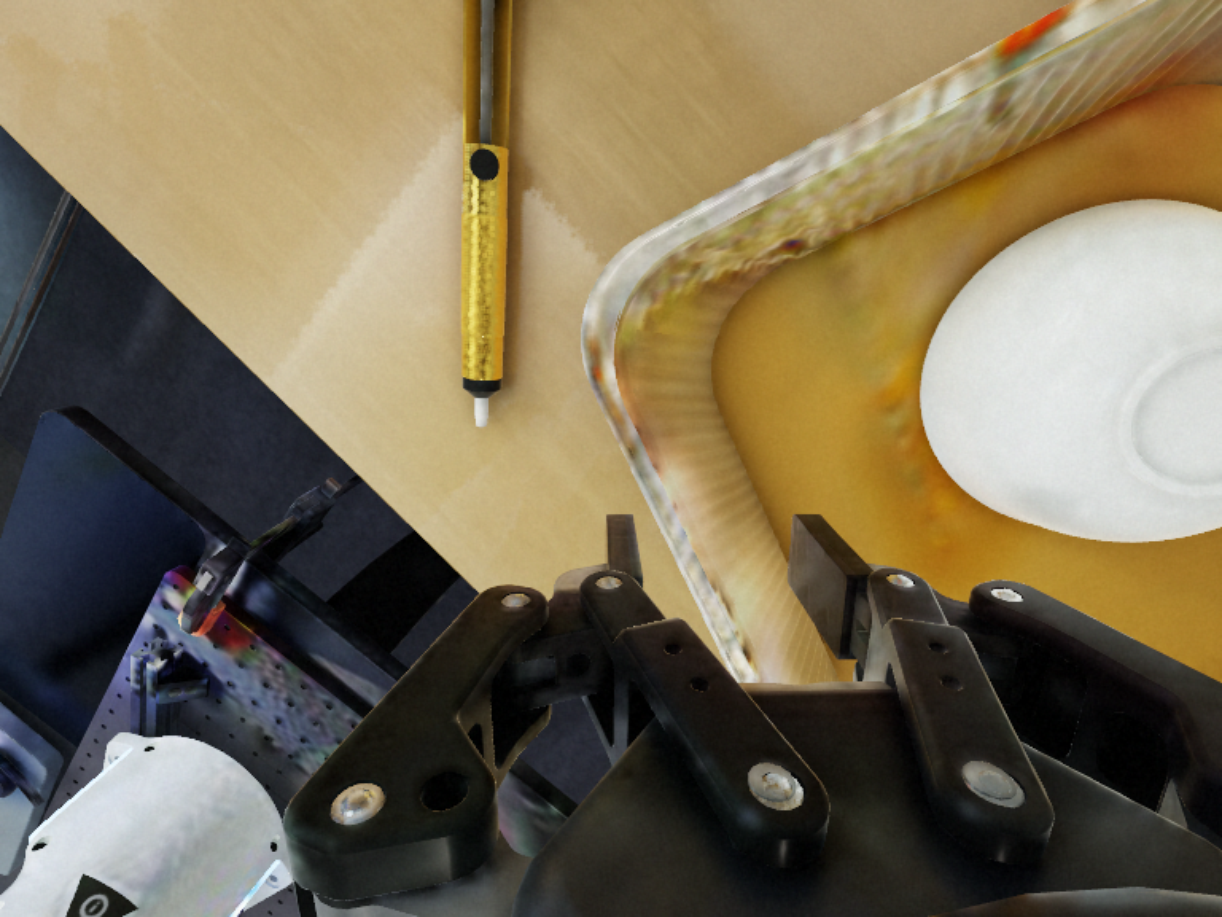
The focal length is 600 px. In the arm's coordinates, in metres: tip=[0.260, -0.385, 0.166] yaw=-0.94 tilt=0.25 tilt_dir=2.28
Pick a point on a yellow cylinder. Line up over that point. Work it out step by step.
Yellow cylinder: pixel (484, 27)
Going straight down, the gripper lands at: (724, 441)
Error right in the image ≈ -0.105 m
Error up in the image ≈ 0.162 m
Image right, in the arm's axes = (cos(yaw), sin(yaw)) = (cos(-0.94), sin(-0.94)) = (0.590, -0.808)
Image up, in the arm's axes = (-sin(yaw), cos(yaw)) = (0.808, 0.590)
Move = error right · image right + error up · image up = -0.105 · (0.590, -0.808) + 0.162 · (0.808, 0.590) = (0.069, 0.180) m
New position = tip + move = (0.260, -0.385) + (0.069, 0.180) = (0.329, -0.205) m
Length of the move = √(0.069² + 0.180²) = 0.193 m
Lined up to begin with (within 0.02 m)? 0.193 ≥ 0.02, so no
